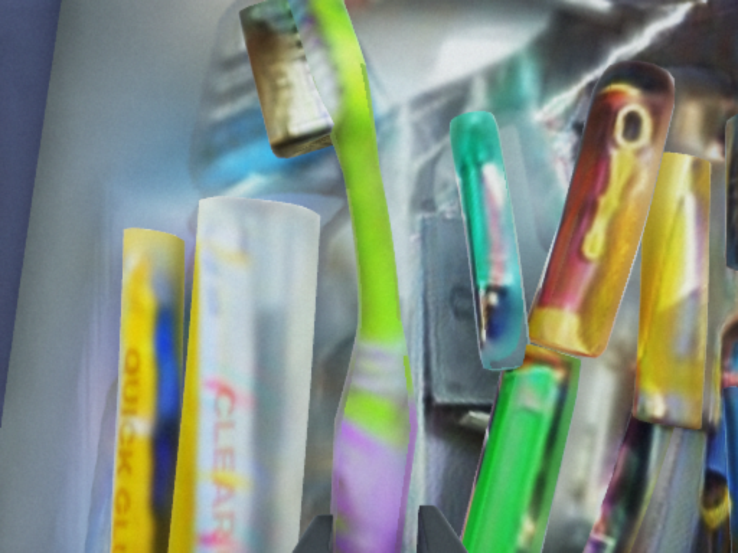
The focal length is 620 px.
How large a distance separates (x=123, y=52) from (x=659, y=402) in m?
0.182

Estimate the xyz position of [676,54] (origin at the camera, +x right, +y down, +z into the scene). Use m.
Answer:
(0.091, -0.066, 0.184)

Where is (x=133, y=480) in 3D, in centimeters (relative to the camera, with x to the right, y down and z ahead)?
(-5.9, 5.1, 15.4)

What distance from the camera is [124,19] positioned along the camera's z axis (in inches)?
7.24

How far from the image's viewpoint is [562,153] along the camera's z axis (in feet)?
0.598

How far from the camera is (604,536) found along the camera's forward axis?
0.169m

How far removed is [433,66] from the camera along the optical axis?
18.4cm

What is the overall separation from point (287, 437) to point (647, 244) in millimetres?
111

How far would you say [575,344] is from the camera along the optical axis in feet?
0.515

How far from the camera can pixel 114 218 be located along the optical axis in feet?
0.568

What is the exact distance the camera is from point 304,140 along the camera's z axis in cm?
11.0

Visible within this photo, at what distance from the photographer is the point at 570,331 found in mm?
157

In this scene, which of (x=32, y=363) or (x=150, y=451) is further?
(x=32, y=363)

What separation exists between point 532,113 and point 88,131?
0.130 meters

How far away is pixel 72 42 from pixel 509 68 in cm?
12.9

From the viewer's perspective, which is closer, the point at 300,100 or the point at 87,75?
the point at 300,100

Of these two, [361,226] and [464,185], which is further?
[464,185]
